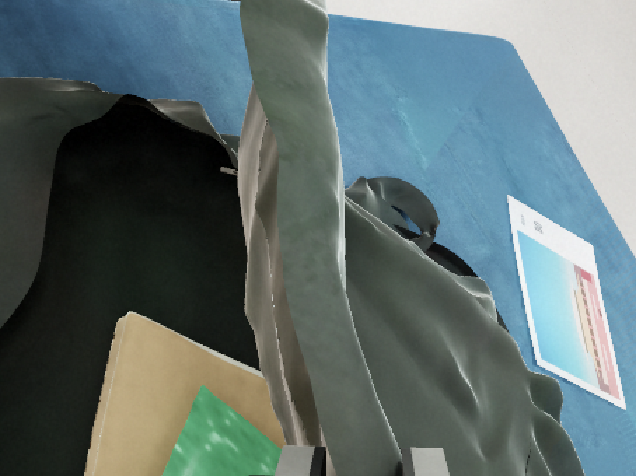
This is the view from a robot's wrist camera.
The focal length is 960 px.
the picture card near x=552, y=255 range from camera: 66.4 cm
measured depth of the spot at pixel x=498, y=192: 66.1 cm
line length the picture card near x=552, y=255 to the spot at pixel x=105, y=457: 41.0 cm
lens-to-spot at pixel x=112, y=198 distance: 41.9 cm
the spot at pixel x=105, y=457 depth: 33.4 cm
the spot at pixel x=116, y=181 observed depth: 42.7 cm
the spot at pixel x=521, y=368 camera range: 47.8 cm
